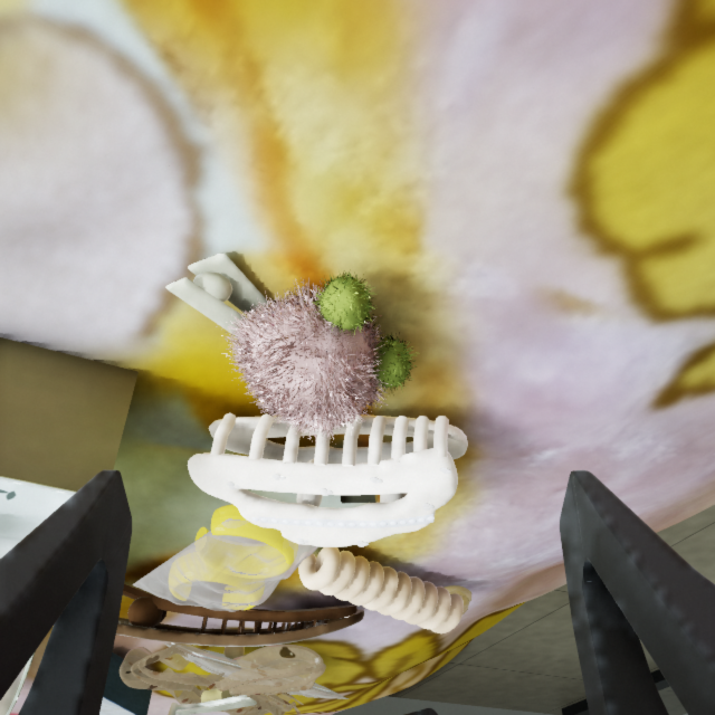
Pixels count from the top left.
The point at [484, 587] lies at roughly 0.336 meters from the camera.
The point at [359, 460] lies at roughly 0.244 meters from the camera.
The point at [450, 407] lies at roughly 0.233 meters from the camera.
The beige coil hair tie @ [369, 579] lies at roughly 0.295 meters from the camera.
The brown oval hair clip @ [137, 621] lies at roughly 0.302 meters from the camera.
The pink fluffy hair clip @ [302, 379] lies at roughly 0.185 meters from the camera.
